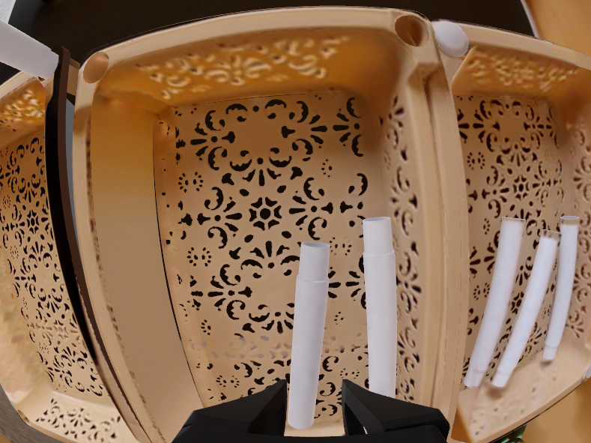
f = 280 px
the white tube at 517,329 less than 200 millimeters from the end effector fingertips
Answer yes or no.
Yes.
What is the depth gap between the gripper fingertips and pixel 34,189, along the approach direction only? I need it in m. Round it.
Approximately 0.02 meters.
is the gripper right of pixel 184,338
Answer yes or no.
Yes.
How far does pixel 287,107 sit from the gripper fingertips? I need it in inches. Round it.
Approximately 6 inches.
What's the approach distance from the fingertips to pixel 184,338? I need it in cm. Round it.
Approximately 4 centimeters.
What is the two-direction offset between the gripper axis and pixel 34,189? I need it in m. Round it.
0.23 meters to the left; 0.11 meters up.
